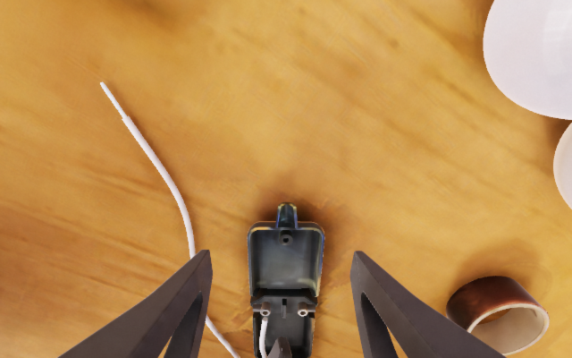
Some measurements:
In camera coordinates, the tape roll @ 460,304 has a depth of 5.8 inches.
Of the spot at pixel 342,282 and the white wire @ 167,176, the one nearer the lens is the white wire @ 167,176.
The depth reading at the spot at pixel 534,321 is 5.7 inches.
